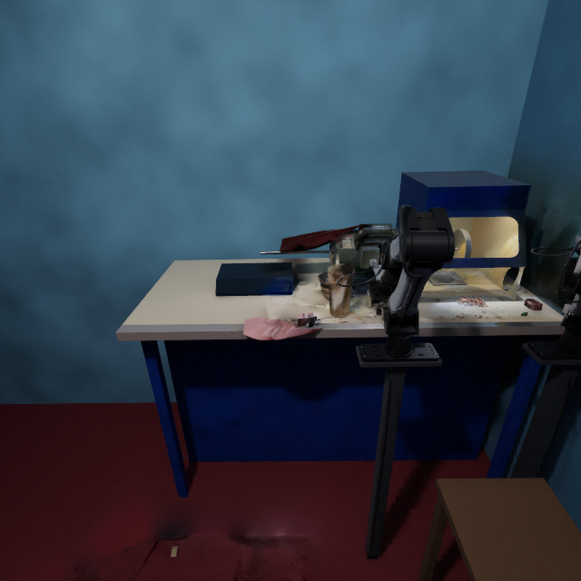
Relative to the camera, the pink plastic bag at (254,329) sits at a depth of 1.09 metres.
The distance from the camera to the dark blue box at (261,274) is 1.35 metres.
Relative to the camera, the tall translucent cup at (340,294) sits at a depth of 1.13 metres.
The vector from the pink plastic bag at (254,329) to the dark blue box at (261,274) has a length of 0.32 metres.
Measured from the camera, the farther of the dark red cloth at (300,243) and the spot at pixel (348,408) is the spot at pixel (348,408).
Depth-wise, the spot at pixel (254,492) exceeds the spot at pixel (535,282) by 0.23 metres.
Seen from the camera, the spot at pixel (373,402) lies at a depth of 1.58 metres.
